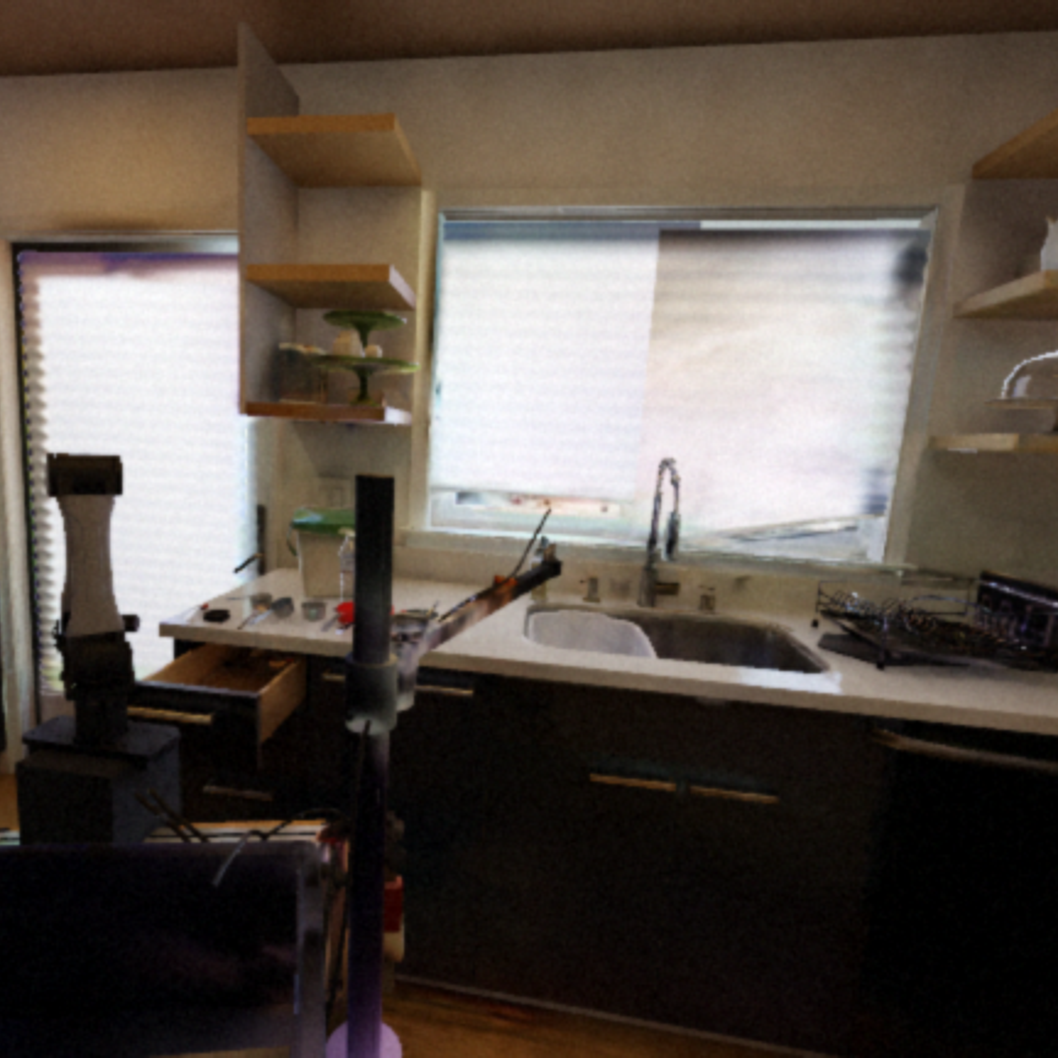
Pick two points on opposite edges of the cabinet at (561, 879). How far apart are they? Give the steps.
True span ≈ 39.8 cm
Edges: (482, 870), (665, 891)
Span in the image = √((665 − 482)² + (891 − 870)²) = 184 px
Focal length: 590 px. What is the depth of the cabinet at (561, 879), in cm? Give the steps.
Depth = focal length × true span ÷ span in the image = 590 × 39.8 ÷ 184 = 127.6 cm
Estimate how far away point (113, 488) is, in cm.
84.5
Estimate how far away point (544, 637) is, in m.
1.680
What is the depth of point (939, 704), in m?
1.122
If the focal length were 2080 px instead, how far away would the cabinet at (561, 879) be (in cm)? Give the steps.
Depth = focal length × true span ÷ span in the image = 2080 × 39.8 ÷ 184 = 449.9 cm
